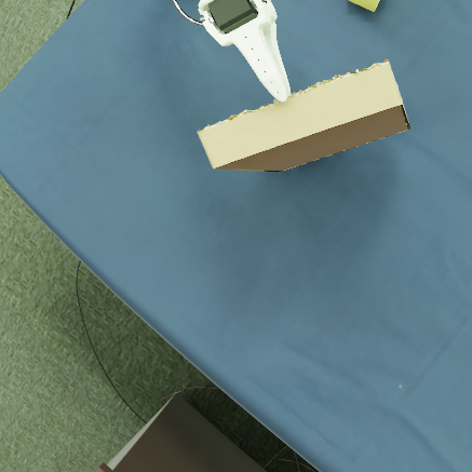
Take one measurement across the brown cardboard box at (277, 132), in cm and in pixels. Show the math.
Physical span ≈ 16.3 cm
Edge pixels: (207, 156), (399, 93)
Span in the image = sqrt((399 - 207)^2 + (156 - 93)^2) = 202 px
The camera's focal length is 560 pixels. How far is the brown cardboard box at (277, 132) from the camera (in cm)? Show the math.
Depth = focal length * physical span / span in the image = 560 * 16.3 / 202 = 45.2 cm
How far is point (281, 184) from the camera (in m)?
0.693
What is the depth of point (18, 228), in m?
1.468
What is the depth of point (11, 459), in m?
1.414
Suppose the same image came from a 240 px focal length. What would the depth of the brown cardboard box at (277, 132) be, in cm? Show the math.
Depth = focal length * physical span / span in the image = 240 * 16.3 / 202 = 19.4 cm
